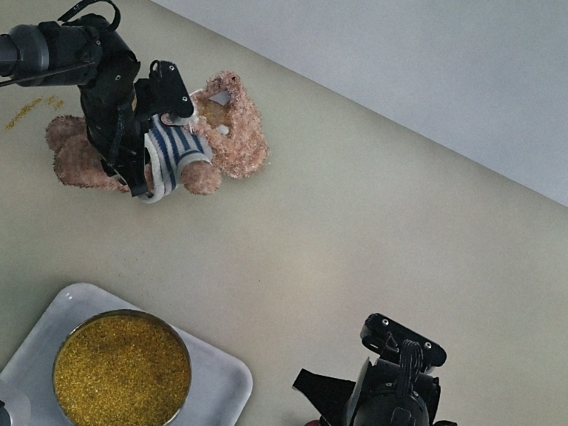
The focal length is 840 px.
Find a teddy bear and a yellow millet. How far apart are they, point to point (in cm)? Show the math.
Teddy bear: at (200, 160), depth ~ 105.8 cm
Yellow millet: at (117, 404), depth ~ 90.0 cm
Offset across the image ~ 28.0 cm
Depth offset = 105.8 - 90.0 = 15.8 cm
Total distance = sqrt(offset across the image**2 + depth offset**2) = sqrt(28.0**2 + 15.8**2) = 32.2 cm
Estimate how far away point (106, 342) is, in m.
0.94
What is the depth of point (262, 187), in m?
1.15
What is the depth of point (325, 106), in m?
1.25
